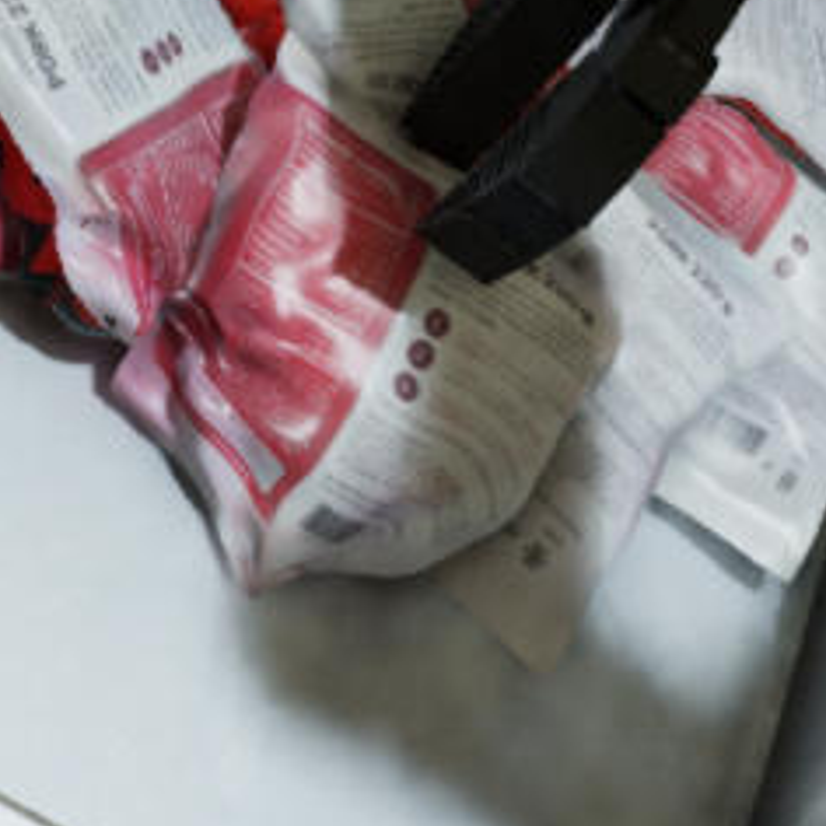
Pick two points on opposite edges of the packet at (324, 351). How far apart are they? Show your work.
Physical size ≈ 12.5 cm
Opposite edges: (195, 262), (529, 493)
Size in pixels = √((529 − 195)² + (493 − 262)²) = 406 px
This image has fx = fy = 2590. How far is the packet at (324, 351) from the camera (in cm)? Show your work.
Depth = focal length × physical size / size in pixels = 2590 × 12.5 / 406 = 79.7 cm
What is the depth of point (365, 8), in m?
0.80
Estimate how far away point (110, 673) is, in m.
0.71
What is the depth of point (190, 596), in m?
0.73
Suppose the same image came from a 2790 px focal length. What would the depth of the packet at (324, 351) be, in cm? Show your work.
Depth = focal length × physical size / size in pixels = 2790 × 12.5 / 406 = 85.9 cm
